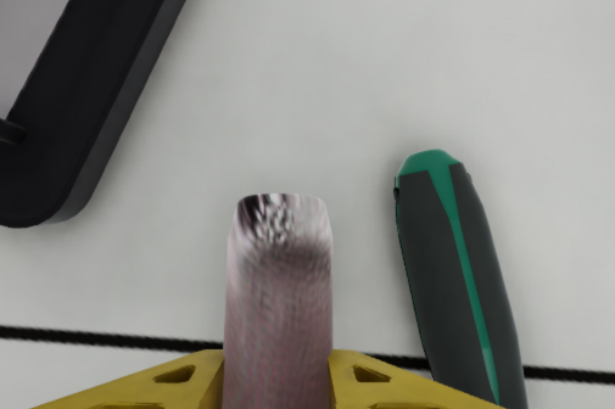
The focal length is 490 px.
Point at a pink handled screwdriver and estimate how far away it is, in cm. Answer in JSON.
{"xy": [274, 279], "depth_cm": 7.9}
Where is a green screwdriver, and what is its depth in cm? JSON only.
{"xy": [437, 190], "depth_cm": 12.0}
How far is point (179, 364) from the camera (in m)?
0.079
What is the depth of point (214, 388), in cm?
7.5
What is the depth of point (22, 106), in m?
0.129
